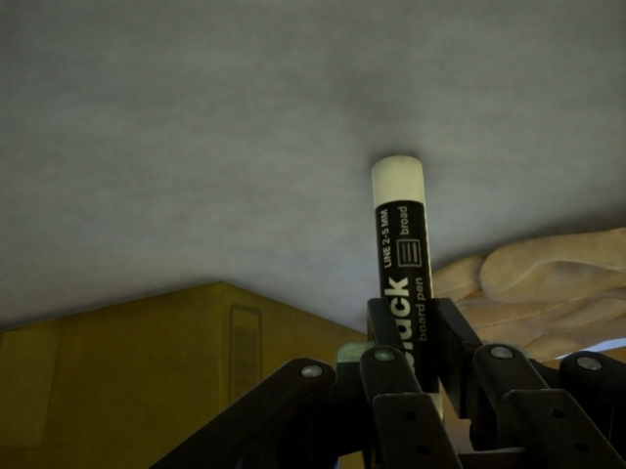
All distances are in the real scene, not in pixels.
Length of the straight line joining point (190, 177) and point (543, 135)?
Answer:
12.8 centimetres
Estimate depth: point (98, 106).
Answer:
14.4 centimetres
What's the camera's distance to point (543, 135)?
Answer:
17.0 centimetres
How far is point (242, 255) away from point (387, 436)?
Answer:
19.7 centimetres
